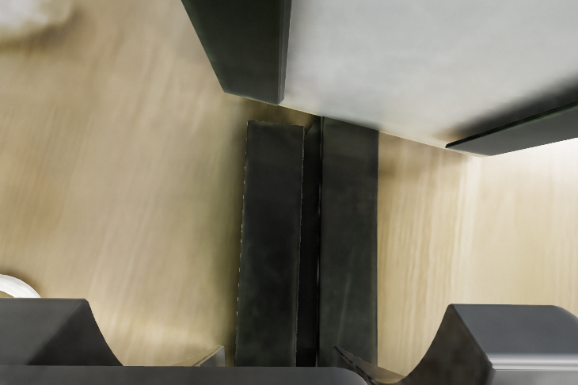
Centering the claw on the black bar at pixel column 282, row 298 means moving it 2 mm to the right and 22 mm up.
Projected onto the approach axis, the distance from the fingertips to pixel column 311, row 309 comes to 16 mm.
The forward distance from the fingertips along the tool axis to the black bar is 9 mm.
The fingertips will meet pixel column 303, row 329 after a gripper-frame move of 11 mm to the right, 1 mm up and 12 mm forward.
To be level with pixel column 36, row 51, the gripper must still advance 71 mm.
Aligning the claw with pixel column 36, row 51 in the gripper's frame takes 121 mm to the left and 122 mm up.
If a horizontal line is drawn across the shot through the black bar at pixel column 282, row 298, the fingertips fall below it.
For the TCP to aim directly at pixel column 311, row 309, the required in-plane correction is 15 mm to the right and 8 mm up.
